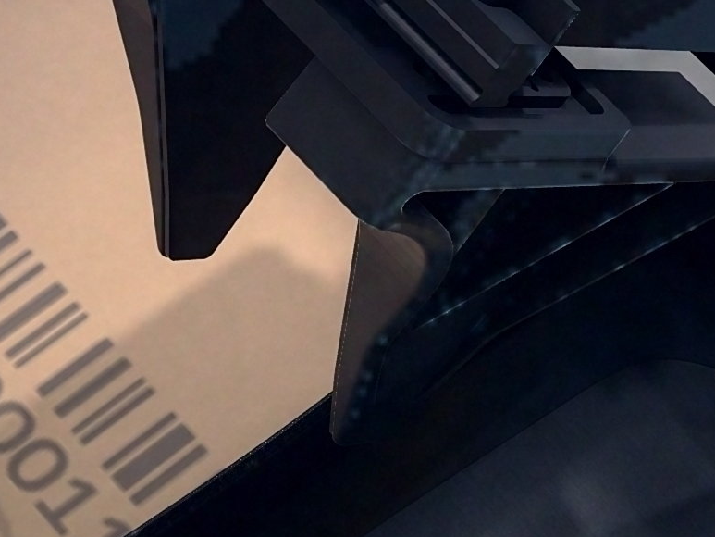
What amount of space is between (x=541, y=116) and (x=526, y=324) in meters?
0.17

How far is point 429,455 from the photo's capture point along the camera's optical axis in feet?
1.91

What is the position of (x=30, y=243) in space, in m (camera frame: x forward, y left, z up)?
(0.625, 0.061, 0.005)

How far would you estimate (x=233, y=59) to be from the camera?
0.50 m

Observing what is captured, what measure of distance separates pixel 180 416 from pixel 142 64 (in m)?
0.13

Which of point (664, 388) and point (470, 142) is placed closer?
point (470, 142)

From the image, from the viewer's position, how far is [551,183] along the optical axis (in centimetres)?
43.5

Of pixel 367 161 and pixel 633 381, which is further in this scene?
pixel 633 381

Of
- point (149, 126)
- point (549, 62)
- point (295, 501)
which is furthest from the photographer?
point (295, 501)

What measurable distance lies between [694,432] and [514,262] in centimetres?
12.2

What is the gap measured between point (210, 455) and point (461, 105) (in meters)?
0.20

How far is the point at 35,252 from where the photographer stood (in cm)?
62.4

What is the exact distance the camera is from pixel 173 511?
538 mm

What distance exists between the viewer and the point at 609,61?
4.432 ft

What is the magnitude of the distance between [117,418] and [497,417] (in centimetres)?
7.1

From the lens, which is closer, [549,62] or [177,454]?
[549,62]

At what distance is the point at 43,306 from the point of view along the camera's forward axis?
619 mm

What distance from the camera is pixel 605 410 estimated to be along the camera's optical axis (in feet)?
1.95

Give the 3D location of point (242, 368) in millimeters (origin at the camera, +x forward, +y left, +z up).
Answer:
(612, 21, -18)

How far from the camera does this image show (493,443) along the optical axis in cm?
58.6

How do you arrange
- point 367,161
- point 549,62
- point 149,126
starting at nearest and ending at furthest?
point 367,161 → point 549,62 → point 149,126

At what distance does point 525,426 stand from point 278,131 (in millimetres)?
184

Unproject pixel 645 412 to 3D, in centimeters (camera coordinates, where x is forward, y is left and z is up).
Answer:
(59.4, -5.1, -2.6)
